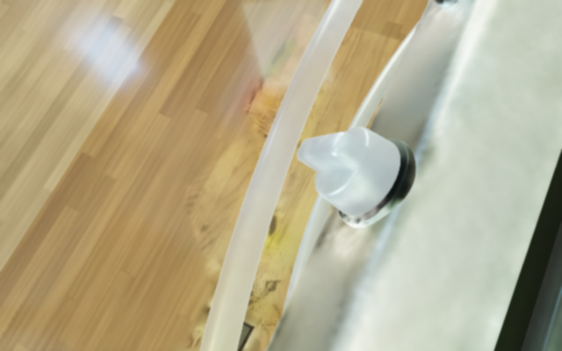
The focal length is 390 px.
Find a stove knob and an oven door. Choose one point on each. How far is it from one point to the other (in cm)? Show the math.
Stove knob: pixel (346, 182), depth ≈ 17.4 cm
Oven door: pixel (239, 276), depth ≈ 26.3 cm
Offset in the image plane ≈ 8.7 cm
Depth offset = 26.3 - 17.4 = 8.9 cm
Total distance = √(offset in the image plane² + depth offset²) = √(8.7² + 8.9²) = 12.4 cm
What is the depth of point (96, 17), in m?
1.49
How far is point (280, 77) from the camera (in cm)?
127.9
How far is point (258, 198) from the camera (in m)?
0.28
